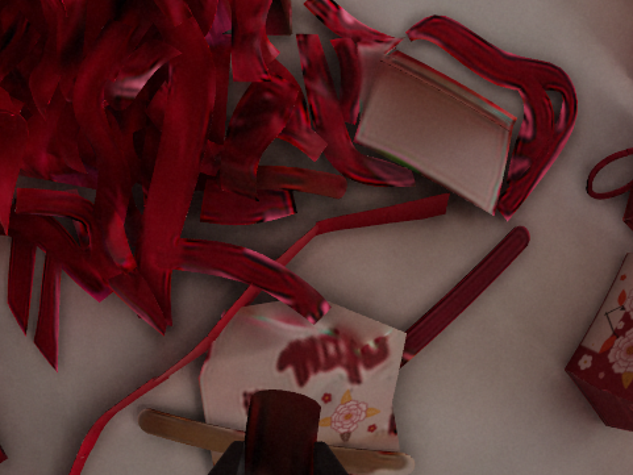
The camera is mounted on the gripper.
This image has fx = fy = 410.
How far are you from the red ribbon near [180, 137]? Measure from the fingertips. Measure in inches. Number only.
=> 5.4
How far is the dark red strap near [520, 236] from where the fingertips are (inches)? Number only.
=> 7.6
